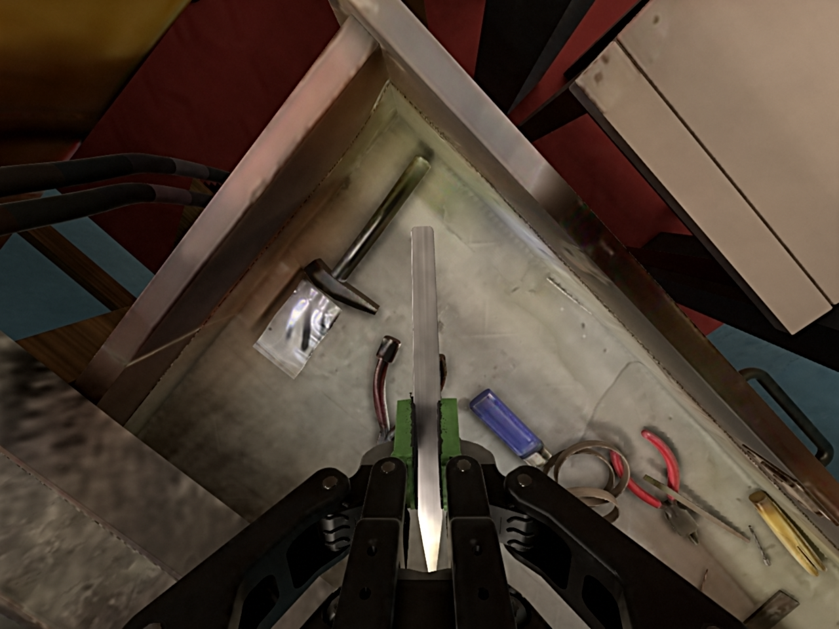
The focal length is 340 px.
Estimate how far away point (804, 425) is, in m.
0.24
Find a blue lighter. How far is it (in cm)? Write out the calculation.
Location: (536, 449)
Edges: (476, 395), (544, 463)
Span in the image = √((544 − 476)² + (463 − 395)²) = 96 px
Real span ≈ 8.5 cm
Distance = focal length × real span ÷ span in the image = 340 × 8.5 ÷ 96 = 30.1 cm
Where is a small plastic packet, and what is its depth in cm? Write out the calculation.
Location: (299, 341)
Edges: (277, 312), (318, 343)
Span in the image = √((318 − 277)² + (343 − 312)²) = 51 px
Real span ≈ 4.2 cm
Distance = focal length × real span ÷ span in the image = 340 × 4.2 ÷ 51 = 28.0 cm
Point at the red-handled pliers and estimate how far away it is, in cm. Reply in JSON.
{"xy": [673, 514], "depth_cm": 30.4}
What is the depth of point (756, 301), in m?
0.42
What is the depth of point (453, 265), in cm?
26.4
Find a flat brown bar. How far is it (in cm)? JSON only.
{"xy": [769, 613], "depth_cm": 33.4}
